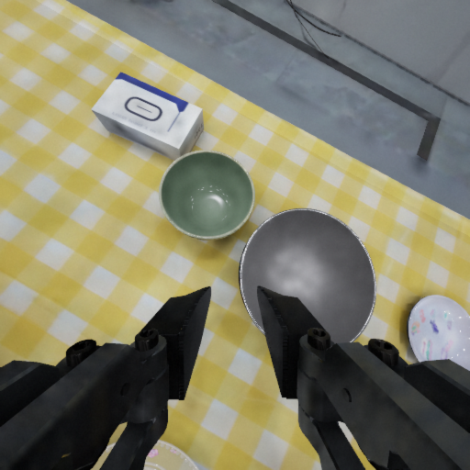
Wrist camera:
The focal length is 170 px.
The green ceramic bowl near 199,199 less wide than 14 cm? yes
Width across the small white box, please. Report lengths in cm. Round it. 7 cm
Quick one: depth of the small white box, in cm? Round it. 20 cm
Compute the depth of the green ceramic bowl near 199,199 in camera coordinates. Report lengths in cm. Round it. 22 cm
